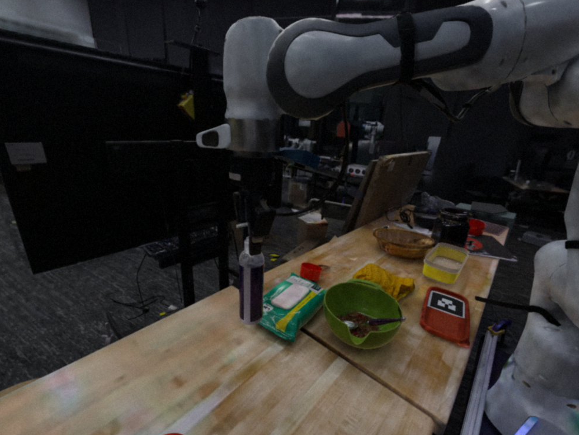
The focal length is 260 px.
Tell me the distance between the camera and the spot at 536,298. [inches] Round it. ~20 inches
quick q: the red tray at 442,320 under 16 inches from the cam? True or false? false
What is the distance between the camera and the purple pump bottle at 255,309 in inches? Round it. ~20 inches
